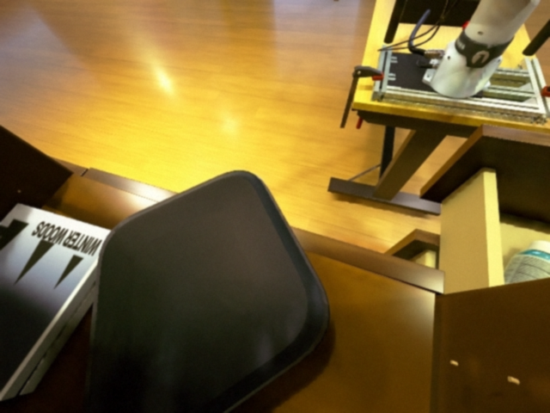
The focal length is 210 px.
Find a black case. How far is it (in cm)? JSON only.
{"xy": [197, 330], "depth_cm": 9.9}
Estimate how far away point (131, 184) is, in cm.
21.8
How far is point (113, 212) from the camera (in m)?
0.19
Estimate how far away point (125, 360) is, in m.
0.10
